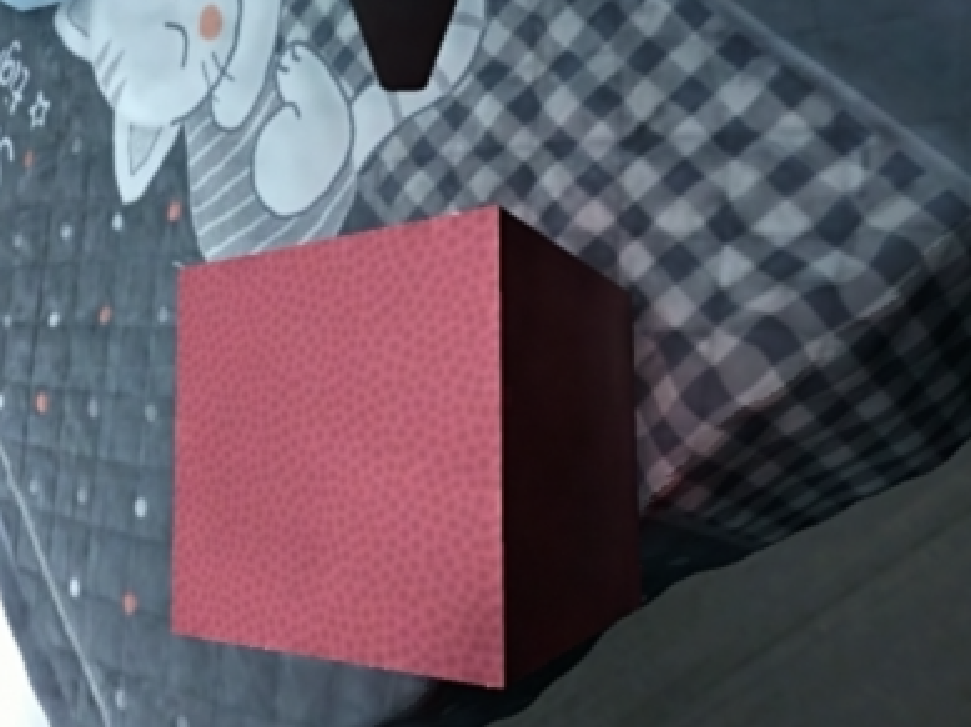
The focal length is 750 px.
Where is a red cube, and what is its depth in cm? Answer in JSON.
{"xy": [435, 428], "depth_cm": 16.2}
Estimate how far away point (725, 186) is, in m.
0.23
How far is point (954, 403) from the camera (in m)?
0.27
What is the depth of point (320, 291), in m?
0.18
